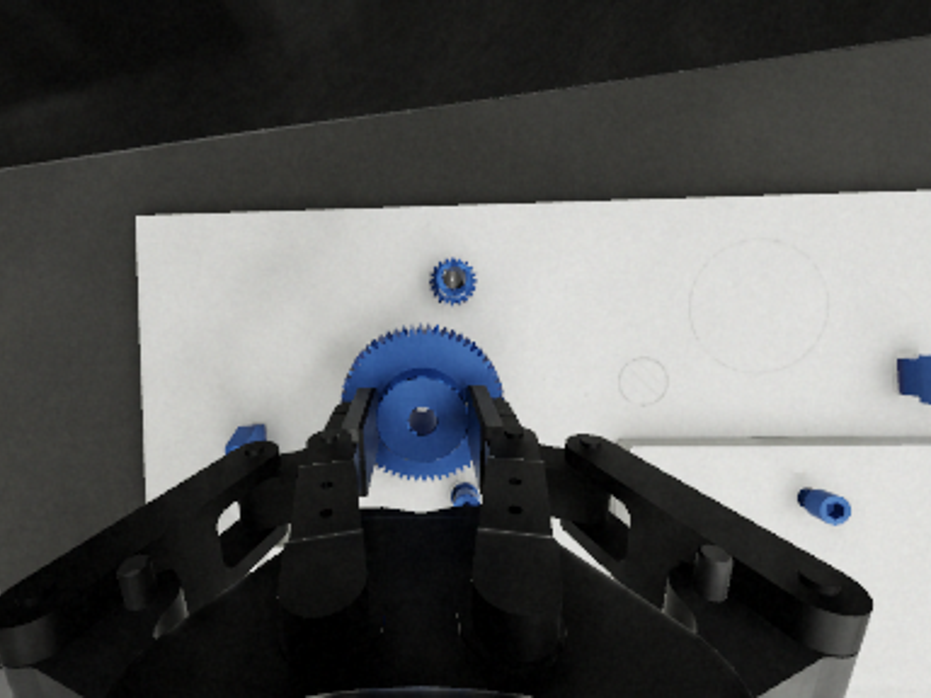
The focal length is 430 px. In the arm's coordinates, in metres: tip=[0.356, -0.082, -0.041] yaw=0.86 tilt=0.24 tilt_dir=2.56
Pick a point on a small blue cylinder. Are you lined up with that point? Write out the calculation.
Small blue cylinder: pixel (837, 510)
Where the gripper would land: (426, 397)
Offset right in the picture ≈ 0.167 m
Offset up in the picture ≈ -0.046 m
Picture right, in the arm's axes = (cos(yaw), sin(yaw)) = (cos(0.86), sin(0.86)) = (0.652, 0.758)
Picture up, in the arm's axes = (-sin(yaw), cos(yaw)) = (-0.758, 0.652)
Move = offset right × picture right + offset up × picture up = 0.167 × (0.652, 0.758) + (-0.046) × (-0.758, 0.652) = (0.144, 0.097) m
New position = tip + move = (0.356, -0.082) + (0.144, 0.097) = (0.500, 0.015) m
Length of the move = √(0.144² + 0.097²) = 0.174 m
Lined up (within 0.02 m)? 0.174 ≥ 0.02, so no
